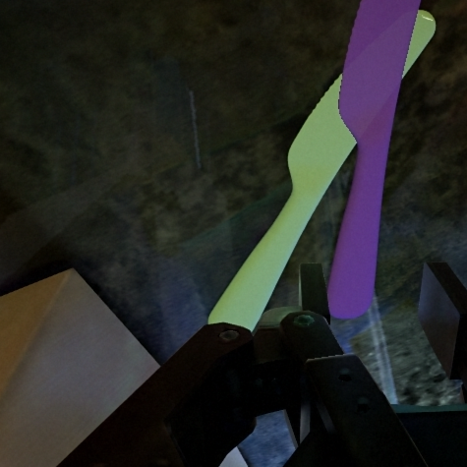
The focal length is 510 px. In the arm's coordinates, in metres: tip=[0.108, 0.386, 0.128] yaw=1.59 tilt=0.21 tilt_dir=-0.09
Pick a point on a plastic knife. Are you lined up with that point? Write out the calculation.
Plastic knife: at (397, 10)
Where the gripper would land: (353, 209)
Gap right in the image ≈ 0.009 m
Gap up in the image ≈ 0.075 m
Image right, in the arm's axes = (cos(yaw), sin(yaw)) = (cos(1.59), sin(1.59)) = (-0.019, 1.000)
Image up, in the arm's axes = (-sin(yaw), cos(yaw)) = (-1.000, -0.019)
Move = gap right × image right + gap up × image up = 0.009 × (-0.019, 1.000) + 0.075 × (-1.000, -0.019) = (-0.075, 0.008) m
New position = tip + move = (0.108, 0.386) + (-0.075, 0.008) = (0.033, 0.394) m
Length of the move = √((-0.075)² + 0.008²) = 0.075 m
Lined up (within 0.02 m)? 0.075 ≥ 0.02, so no
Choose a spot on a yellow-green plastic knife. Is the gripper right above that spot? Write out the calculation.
Yellow-green plastic knife: at (245, 297)
Where the gripper would land: (353, 209)
Gap right in the image ≈ -0.048 m
Gap up in the image ≈ -0.049 m
Image right, in the arm's axes = (cos(yaw), sin(yaw)) = (cos(1.59), sin(1.59)) = (-0.019, 1.000)
Image up, in the arm's axes = (-sin(yaw), cos(yaw)) = (-1.000, -0.019)
Move = gap right × image right + gap up × image up = -0.048 × (-0.019, 1.000) + (-0.049) × (-1.000, -0.019) = (0.050, -0.047) m
New position = tip + move = (0.108, 0.386) + (0.050, -0.047) = (0.158, 0.339) m
Length of the move = √(0.050² + (-0.047)²) = 0.069 m
Lined up (within 0.02 m)? 0.069 ≥ 0.02, so no
